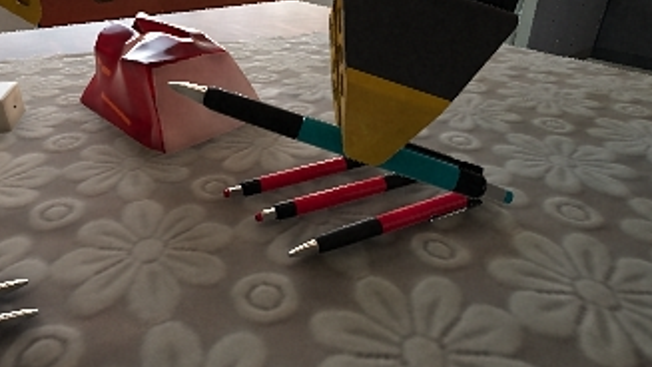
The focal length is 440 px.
Along the viewing direction, how far away is pixel column 391, row 54? Tell me briefly.
Looking through the camera, pixel column 391, row 54 is about 14.2 centimeters away.
Along the viewing direction, how far away is pixel column 521, row 174? Tell me briefly.
Looking through the camera, pixel column 521, row 174 is about 32.2 centimeters away.
Along the viewing direction, how far away is pixel column 591, row 262? Tell me briefly.
Looking through the camera, pixel column 591, row 262 is about 24.8 centimeters away.
